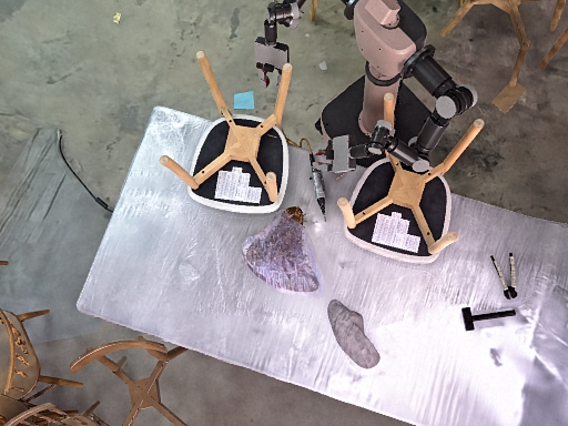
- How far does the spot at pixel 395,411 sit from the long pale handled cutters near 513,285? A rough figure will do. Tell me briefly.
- Somewhere around 2 ft.
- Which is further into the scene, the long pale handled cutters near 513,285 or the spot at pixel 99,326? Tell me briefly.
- Looks like the spot at pixel 99,326.
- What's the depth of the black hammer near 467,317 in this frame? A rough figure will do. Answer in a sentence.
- That's 10 ft.
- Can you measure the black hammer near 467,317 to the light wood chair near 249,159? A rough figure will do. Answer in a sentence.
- The distance is about 4 ft.
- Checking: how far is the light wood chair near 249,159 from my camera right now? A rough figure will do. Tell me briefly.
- Roughly 11 ft.
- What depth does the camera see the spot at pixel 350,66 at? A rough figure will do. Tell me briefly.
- Somewhere near 14 ft.
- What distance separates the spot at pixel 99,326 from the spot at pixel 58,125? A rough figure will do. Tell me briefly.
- ~4 ft
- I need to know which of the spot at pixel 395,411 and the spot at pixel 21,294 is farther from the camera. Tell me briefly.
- the spot at pixel 21,294
